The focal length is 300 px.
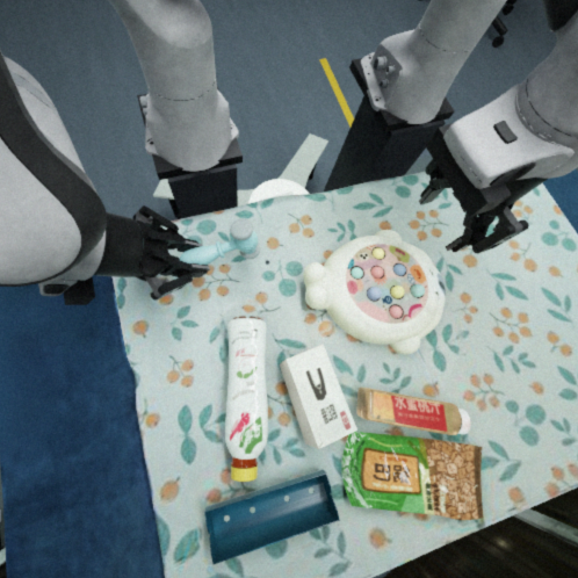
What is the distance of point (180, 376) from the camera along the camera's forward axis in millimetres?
460

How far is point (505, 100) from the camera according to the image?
0.901 ft

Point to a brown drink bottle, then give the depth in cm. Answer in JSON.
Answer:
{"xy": [367, 402], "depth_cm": 45.4}

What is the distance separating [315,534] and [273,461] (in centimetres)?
10.9

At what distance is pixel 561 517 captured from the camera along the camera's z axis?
921 millimetres

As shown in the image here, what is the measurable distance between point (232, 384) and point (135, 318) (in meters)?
0.204

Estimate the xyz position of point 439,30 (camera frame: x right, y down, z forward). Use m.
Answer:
(0.254, -0.447, 0.536)

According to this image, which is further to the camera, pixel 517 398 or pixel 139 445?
pixel 517 398

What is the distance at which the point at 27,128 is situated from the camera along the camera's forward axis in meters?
0.128

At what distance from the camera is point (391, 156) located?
769mm

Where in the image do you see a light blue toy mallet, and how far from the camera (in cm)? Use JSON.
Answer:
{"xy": [248, 250], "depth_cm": 45.1}

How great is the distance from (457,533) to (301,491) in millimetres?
236

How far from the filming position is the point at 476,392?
0.533m

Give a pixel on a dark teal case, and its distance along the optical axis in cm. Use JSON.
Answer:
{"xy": [269, 500], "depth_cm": 43.1}

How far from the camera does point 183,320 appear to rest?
0.487 m

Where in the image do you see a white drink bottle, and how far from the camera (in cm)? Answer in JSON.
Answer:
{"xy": [239, 434], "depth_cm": 39.9}

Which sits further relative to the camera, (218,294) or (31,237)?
(218,294)

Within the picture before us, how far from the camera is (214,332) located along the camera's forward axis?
49.0cm

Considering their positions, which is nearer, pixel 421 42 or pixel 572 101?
pixel 572 101

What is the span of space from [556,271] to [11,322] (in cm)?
99.4

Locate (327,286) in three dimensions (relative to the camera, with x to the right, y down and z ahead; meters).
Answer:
(0.059, -0.005, 0.503)
